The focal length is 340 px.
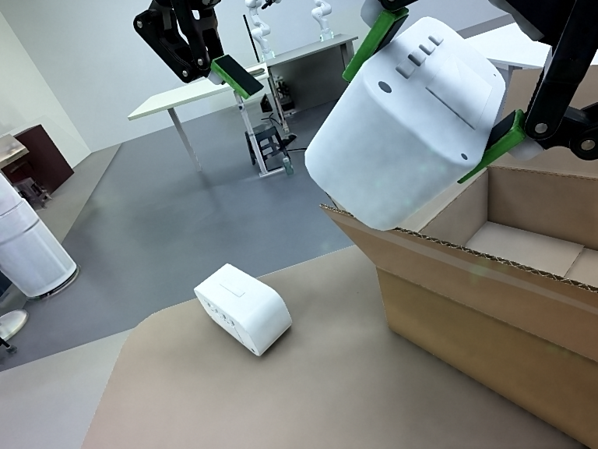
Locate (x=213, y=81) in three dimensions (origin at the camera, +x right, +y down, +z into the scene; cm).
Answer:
(-6.9, -11.6, 28.0)

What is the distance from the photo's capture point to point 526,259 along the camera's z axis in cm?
44.3

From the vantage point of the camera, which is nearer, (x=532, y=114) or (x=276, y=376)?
(x=532, y=114)

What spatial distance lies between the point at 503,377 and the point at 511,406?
33 mm

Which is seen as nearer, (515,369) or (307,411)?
(515,369)

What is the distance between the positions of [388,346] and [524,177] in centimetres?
28.0

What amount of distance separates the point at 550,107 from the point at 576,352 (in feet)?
0.616

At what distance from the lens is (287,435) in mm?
353

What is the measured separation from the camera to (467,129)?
0.539ft

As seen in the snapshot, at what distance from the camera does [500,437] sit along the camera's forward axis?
0.989 feet

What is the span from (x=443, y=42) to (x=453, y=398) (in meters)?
0.316

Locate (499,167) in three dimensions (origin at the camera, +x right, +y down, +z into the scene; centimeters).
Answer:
(27.0, -7.6, 46.4)

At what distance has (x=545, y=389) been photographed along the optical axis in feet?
0.916

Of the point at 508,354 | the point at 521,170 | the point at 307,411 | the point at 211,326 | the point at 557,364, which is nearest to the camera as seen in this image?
the point at 557,364

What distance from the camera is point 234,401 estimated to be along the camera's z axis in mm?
402

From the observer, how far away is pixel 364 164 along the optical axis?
16.5 centimetres

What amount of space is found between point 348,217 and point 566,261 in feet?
1.088

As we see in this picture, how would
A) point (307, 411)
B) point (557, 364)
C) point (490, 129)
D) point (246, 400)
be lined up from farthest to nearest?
point (246, 400) → point (307, 411) → point (557, 364) → point (490, 129)

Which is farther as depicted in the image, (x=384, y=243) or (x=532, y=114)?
(x=384, y=243)

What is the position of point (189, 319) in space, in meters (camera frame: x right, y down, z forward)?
(-0.172, 0.148, 0.540)

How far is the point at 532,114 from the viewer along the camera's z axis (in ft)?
0.493

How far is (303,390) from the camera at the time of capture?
15.29 inches
